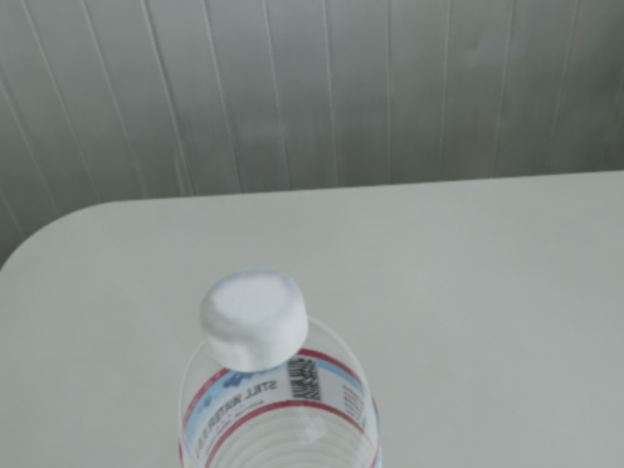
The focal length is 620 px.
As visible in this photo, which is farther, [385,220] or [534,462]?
[385,220]

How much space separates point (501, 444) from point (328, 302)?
143 millimetres

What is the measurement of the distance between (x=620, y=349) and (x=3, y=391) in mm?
383

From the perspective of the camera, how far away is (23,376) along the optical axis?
0.402m

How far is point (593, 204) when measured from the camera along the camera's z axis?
482 millimetres

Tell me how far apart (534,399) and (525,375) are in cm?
1.7

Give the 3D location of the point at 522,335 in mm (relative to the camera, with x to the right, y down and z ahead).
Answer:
(131, 63, 392)

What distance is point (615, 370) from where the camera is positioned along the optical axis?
367 millimetres

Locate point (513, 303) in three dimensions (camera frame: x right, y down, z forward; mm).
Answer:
(132, 46, 412)

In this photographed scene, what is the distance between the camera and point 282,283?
166 mm

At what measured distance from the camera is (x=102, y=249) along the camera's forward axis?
1.618 ft

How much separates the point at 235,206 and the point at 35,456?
0.793ft

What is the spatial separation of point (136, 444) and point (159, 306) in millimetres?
109

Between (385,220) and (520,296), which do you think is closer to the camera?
(520,296)

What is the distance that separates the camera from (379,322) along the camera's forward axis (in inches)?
16.15

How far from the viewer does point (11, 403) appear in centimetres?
38.6

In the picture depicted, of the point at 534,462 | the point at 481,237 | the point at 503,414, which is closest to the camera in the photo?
the point at 534,462

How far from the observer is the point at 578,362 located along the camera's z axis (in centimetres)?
37.3

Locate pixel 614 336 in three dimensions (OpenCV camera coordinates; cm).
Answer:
(18.4, 6.3, 38.5)

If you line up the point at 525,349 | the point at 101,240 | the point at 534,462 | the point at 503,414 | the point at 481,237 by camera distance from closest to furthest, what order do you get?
the point at 534,462 → the point at 503,414 → the point at 525,349 → the point at 481,237 → the point at 101,240

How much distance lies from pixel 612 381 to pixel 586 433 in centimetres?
4.0

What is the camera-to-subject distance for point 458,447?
1.111 feet
